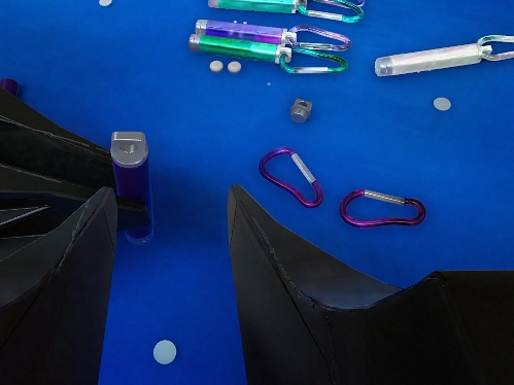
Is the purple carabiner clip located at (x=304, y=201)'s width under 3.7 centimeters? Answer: Yes
